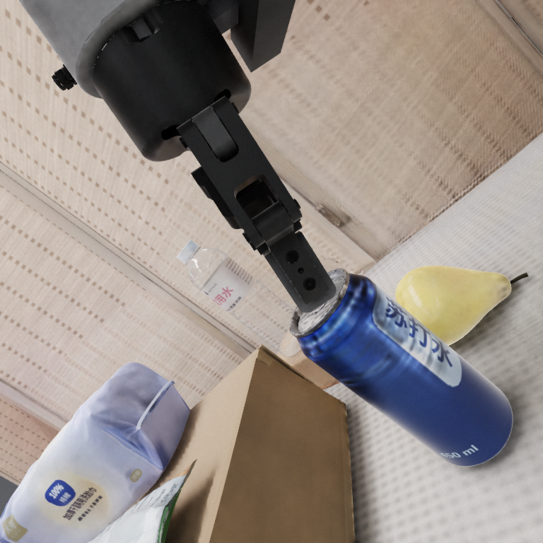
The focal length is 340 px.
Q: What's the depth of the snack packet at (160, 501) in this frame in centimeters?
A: 23.5 centimetres
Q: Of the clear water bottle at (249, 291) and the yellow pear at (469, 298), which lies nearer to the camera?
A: The yellow pear
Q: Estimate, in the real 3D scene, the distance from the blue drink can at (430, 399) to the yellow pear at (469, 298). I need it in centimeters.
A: 12.3 centimetres
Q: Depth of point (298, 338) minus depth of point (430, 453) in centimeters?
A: -4.7 centimetres
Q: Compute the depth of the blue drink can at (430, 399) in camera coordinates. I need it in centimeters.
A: 20.6 centimetres
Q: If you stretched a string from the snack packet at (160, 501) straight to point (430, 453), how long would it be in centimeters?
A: 20.3 centimetres
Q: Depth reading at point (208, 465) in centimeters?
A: 27.6 centimetres
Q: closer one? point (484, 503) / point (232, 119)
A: Point (232, 119)
